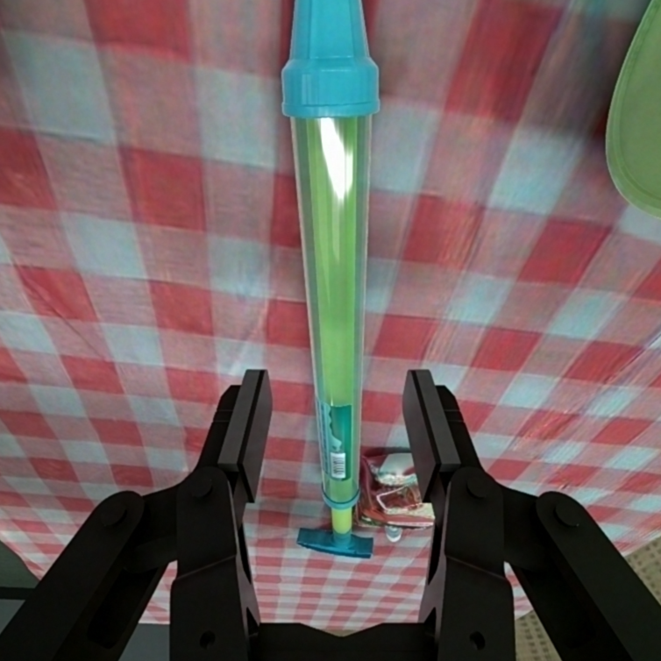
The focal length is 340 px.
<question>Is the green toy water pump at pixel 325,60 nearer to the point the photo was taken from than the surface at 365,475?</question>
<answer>Yes</answer>
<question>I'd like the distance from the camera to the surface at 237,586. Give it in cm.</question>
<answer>Approx. 6.3 cm</answer>
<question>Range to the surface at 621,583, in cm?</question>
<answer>Approx. 6.7 cm</answer>
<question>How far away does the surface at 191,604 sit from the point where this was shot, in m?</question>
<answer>Approx. 0.061 m</answer>
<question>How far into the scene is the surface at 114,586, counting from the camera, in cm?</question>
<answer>Approx. 8.4 cm</answer>
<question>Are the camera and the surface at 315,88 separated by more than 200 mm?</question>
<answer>No</answer>
